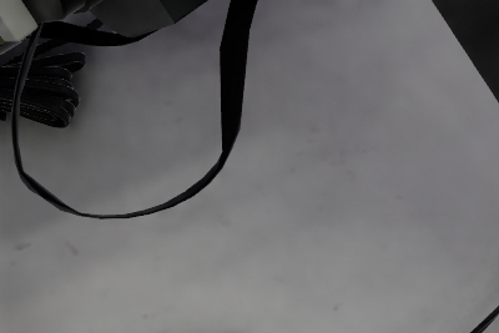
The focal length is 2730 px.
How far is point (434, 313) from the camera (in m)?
0.807
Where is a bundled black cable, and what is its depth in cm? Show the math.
Location: (46, 109)
Edge pixels: (46, 124), (56, 54)
Size in the image = √((56 - 46)² + (124 - 54)²) = 71 px
Actual size ≈ 2.1 cm
Depth = focal length × actual size / size in the image = 2730 × 2.1 / 71 = 80.7 cm
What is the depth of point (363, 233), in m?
0.815
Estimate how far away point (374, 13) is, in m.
0.842
